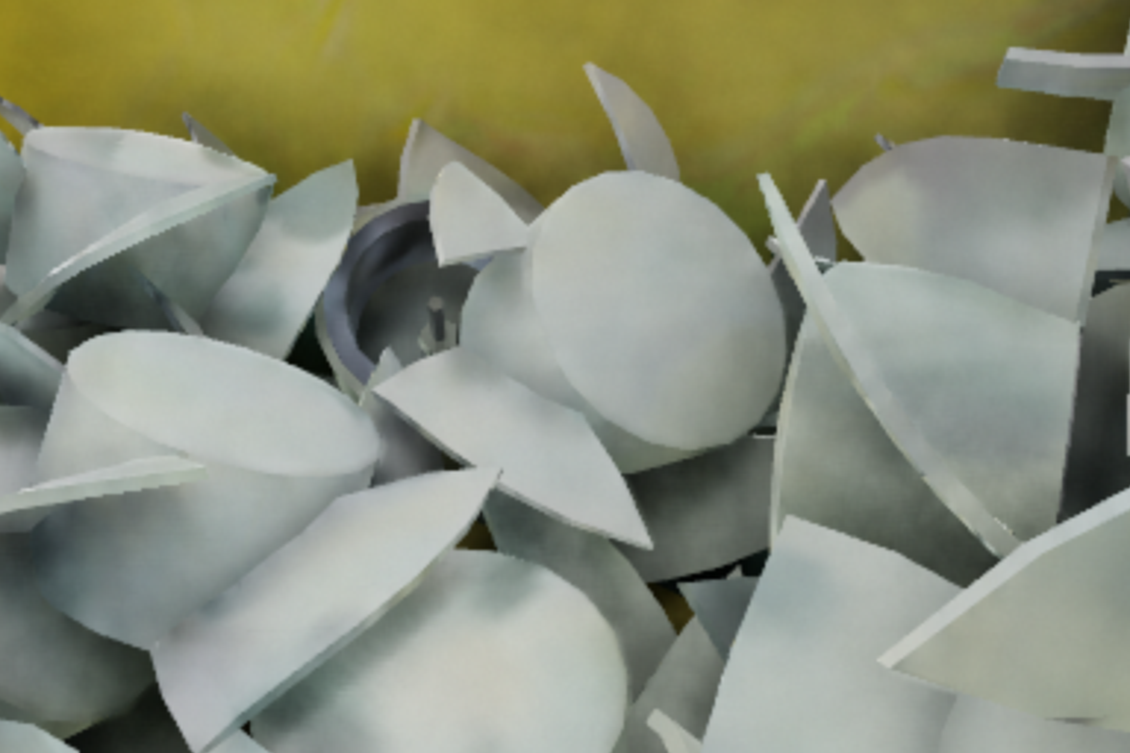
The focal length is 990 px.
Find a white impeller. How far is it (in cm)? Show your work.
Position in the image: (642, 316)
Endpoints: (430, 201), (767, 417)
Span in the image = √((767 - 430)² + (417 - 201)²) = 400 px
Physical span ≈ 3.4 cm
Distance from the camera = focal length × physical span / span in the image = 990 × 3.4 / 400 = 8.4 cm
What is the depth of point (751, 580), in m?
0.061
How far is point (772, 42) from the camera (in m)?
0.111
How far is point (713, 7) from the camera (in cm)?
11.0
